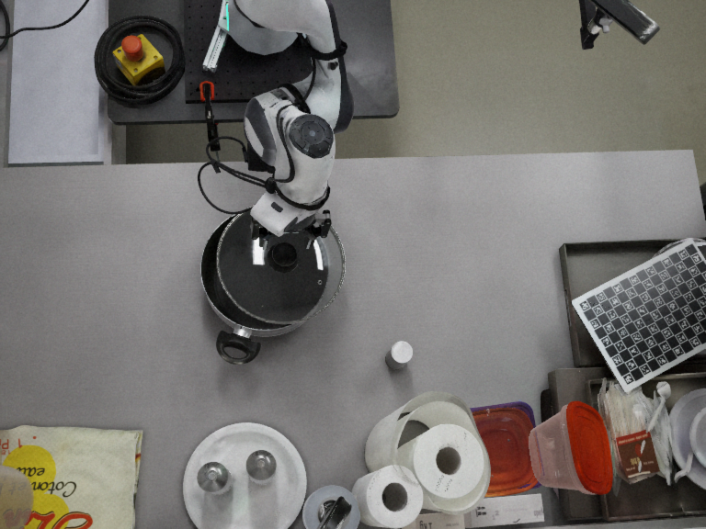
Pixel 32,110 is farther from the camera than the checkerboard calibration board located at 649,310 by 0.31 m.
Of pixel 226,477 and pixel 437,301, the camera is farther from pixel 437,301.
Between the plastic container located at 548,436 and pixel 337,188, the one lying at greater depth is pixel 337,188.
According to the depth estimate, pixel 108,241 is 1.78 m from the camera.
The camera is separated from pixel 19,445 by 1.65 m.
